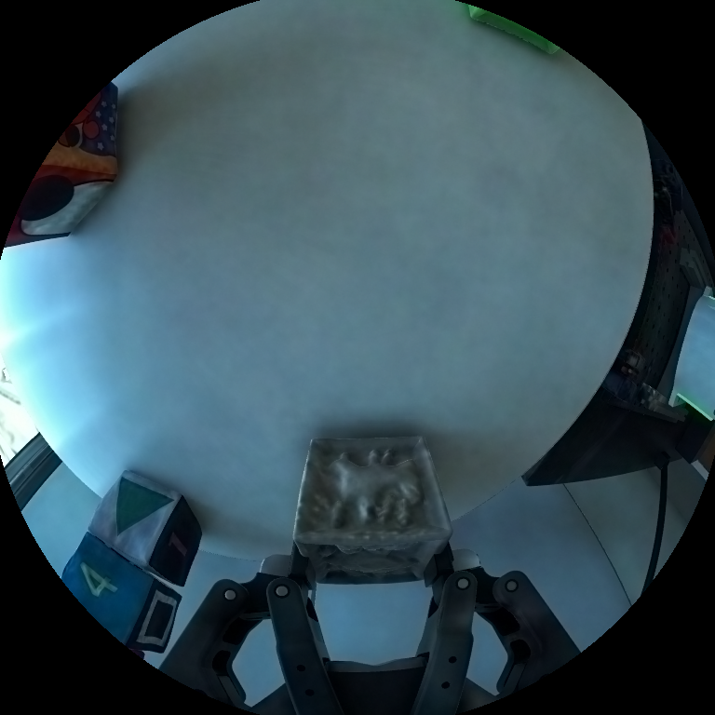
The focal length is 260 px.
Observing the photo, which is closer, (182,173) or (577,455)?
(182,173)

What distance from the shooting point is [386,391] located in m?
0.12

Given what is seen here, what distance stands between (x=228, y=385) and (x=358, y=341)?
7.1cm

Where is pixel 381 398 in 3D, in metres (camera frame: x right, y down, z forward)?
(0.011, 0.020, 0.121)

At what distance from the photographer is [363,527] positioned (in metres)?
0.08

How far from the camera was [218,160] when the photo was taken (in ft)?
0.25

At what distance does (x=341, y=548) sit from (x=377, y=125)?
0.16 meters

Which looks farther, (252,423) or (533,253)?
(252,423)

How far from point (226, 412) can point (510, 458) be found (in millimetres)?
179

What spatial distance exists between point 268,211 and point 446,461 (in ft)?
0.52

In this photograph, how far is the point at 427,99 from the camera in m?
0.07

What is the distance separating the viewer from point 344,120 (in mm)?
72

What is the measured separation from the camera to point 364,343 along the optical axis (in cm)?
11.0

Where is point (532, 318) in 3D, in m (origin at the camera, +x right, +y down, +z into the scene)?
(0.086, -0.019, 0.103)

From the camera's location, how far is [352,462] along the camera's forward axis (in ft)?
0.35

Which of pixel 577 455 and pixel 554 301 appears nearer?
pixel 554 301

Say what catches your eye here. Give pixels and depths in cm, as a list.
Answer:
- cube [121, 519]: 11.2 cm
- gray block [344, 532]: 7.2 cm

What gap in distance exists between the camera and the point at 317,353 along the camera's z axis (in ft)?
0.37
